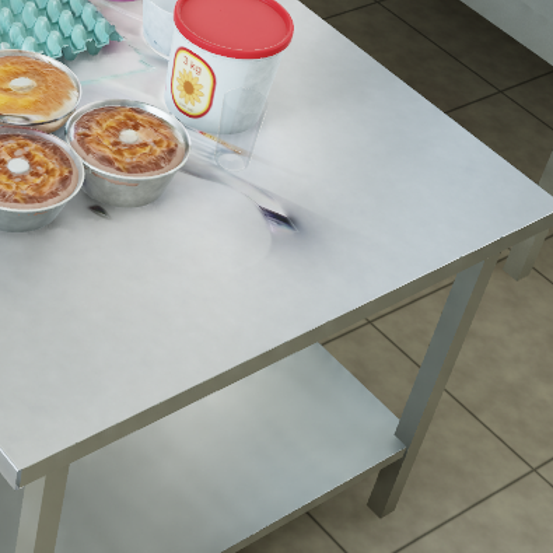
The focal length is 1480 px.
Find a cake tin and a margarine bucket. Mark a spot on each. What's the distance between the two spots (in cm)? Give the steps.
Cake tin: pixel (11, 219), depth: about 216.5 cm
Margarine bucket: pixel (226, 31), depth: about 238.3 cm
Gap in the image plane: about 44.4 cm
Depth gap = 238.3 - 216.5 = 21.8 cm
Total distance = sqrt(gap in the image plane^2 + depth gap^2) = sqrt(44.4^2 + 21.8^2) = 49.5 cm
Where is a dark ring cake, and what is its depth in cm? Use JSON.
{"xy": [53, 175], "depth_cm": 220.0}
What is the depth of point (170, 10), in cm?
270.6
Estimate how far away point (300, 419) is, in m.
2.85
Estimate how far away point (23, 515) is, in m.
2.13
